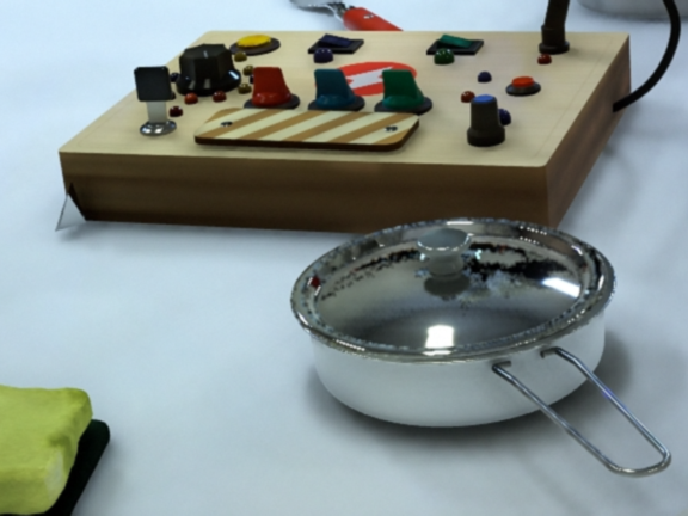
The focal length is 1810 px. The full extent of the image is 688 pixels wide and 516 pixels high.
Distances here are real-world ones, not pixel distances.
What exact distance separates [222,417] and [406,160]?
14.2cm

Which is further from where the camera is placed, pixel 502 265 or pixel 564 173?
pixel 564 173

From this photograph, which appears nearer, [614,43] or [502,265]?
[502,265]

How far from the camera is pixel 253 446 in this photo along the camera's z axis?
0.536 metres

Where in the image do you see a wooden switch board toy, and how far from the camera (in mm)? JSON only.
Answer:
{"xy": [502, 117], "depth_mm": 672}

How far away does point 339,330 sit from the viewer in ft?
1.780

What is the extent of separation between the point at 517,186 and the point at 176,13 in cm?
37.2

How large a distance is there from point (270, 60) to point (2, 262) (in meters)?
0.160

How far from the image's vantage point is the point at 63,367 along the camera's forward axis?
0.596 m

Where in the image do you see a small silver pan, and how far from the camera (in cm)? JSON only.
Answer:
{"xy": [367, 375], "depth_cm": 53.0}

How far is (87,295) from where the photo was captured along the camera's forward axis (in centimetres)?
64.6

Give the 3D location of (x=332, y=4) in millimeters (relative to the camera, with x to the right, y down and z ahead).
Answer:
(-6, -129, 921)

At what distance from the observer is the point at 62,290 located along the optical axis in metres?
0.652

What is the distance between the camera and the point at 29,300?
64.8cm

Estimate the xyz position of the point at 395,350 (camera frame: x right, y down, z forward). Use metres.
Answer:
(0.015, 0.027, 0.519)

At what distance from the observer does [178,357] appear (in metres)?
0.594

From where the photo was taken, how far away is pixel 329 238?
2.197 feet

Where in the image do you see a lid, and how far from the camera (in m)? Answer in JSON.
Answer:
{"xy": [395, 284], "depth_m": 0.552}

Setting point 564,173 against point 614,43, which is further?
point 614,43

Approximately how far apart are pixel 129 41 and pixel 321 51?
7.61 inches
